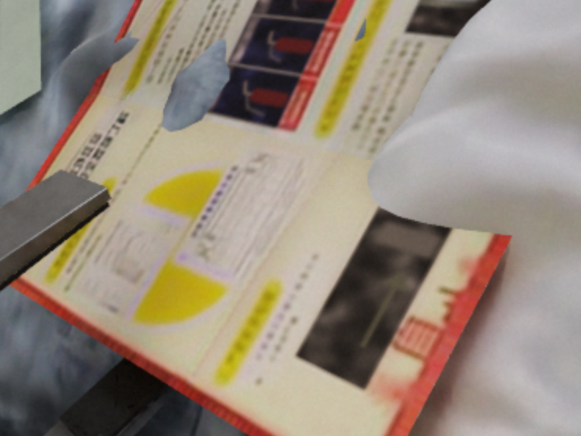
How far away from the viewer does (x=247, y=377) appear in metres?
0.211

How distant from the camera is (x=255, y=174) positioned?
251mm

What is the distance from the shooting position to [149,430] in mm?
263

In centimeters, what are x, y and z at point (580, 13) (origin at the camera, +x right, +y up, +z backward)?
(8.0, 5.6, -20.9)

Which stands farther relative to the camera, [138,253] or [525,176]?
[138,253]

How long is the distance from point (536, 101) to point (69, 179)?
0.446ft

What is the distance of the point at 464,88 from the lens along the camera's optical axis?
0.215 meters

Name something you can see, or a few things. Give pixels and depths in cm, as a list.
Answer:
- cream brochure (255, 311): 22.2 cm

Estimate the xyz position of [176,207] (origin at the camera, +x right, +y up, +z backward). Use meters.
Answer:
(-0.043, 0.003, -0.261)

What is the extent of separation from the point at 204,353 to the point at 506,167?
10.6 centimetres

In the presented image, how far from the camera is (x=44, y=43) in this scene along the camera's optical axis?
36.4cm

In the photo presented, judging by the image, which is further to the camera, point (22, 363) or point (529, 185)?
point (22, 363)

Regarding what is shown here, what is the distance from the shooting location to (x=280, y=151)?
0.251 metres

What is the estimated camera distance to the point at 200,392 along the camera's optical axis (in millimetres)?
215

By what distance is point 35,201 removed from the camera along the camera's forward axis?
20.4cm

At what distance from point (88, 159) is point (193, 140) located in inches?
2.19
